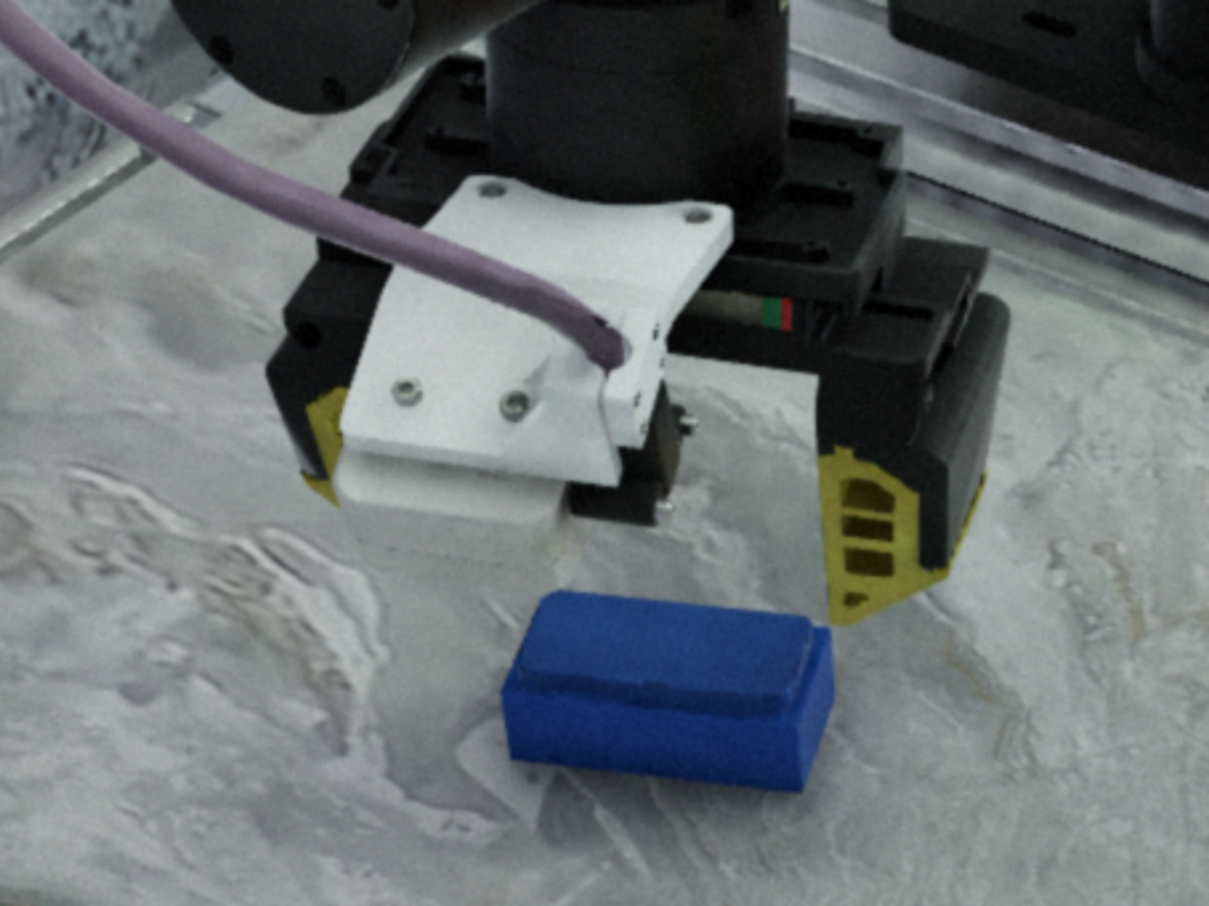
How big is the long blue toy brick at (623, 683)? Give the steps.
True size ≈ 6.8 cm
Endpoints: (510, 670), (831, 708)
Size in the image = sqrt((831 - 510)^2 + (708 - 670)^2) = 323 px
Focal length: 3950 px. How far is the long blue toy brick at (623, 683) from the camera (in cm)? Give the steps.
Distance from the camera = focal length * true size / size in the image = 3950 * 6.8 / 323 = 83.2 cm
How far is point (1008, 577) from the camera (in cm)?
87.2
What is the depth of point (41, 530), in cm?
90.7
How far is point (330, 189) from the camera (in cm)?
100.7
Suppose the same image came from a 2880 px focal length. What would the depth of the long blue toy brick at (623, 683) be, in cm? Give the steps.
Distance from the camera = focal length * true size / size in the image = 2880 * 6.8 / 323 = 60.6 cm
